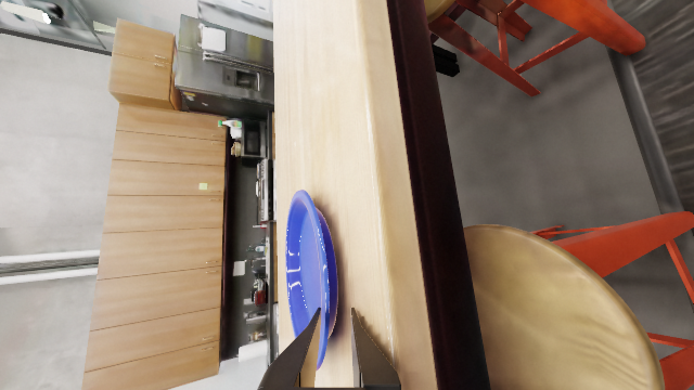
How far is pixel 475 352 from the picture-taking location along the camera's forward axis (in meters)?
0.20

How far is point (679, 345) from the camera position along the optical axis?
1.520 ft

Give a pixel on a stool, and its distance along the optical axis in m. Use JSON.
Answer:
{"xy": [499, 13], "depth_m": 0.806}

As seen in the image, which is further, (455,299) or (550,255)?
(550,255)

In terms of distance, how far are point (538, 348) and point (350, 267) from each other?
1.133 feet

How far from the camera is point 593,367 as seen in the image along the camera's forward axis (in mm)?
267

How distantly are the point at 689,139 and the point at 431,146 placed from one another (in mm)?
921

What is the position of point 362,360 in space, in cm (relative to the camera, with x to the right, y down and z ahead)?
(1.0, 10.1, 13.0)

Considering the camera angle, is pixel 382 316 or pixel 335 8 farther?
pixel 335 8

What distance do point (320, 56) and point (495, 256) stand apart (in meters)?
0.43

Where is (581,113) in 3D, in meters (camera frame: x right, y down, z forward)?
(0.850, -0.296, 0.768)

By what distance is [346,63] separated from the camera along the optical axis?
21.3cm

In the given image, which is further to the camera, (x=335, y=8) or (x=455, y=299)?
(x=335, y=8)

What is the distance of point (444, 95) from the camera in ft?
4.30

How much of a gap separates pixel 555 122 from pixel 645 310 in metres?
0.67

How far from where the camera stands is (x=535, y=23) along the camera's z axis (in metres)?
0.90

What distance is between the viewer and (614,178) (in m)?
0.70

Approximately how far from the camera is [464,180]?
1.18 metres
